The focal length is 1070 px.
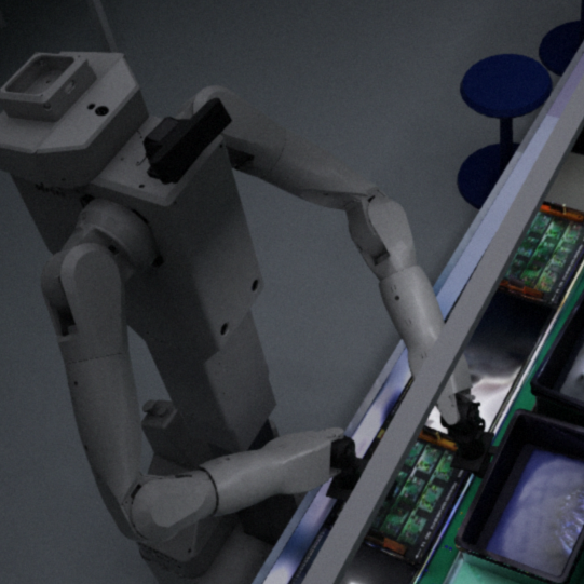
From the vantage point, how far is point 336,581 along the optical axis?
143.4 centimetres

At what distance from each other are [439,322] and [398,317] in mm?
84

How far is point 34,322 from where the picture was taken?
12.949 feet

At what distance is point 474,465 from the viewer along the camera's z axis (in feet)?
7.349

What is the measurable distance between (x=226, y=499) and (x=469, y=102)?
2.101 metres

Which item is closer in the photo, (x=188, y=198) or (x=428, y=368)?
(x=428, y=368)

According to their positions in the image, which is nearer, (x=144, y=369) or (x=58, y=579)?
(x=58, y=579)

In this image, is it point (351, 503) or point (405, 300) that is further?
point (405, 300)

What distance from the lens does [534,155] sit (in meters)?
2.978

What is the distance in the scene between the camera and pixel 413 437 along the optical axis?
5.116 feet

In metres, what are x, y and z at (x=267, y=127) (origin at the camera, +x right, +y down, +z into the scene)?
(-0.048, -0.321, 2.110)

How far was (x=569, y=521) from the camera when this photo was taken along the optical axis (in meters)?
1.998

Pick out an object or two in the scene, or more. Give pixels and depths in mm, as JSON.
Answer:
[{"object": "black board rack", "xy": [393, 548], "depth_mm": 2298}, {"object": "big black crate", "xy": [523, 490], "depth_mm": 2062}]

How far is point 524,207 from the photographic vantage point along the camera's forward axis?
1.795m

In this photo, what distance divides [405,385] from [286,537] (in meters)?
0.458

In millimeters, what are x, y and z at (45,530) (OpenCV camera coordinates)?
(-773, 750, 3379)

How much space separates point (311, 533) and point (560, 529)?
59.2cm

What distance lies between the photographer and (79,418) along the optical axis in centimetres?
185.6
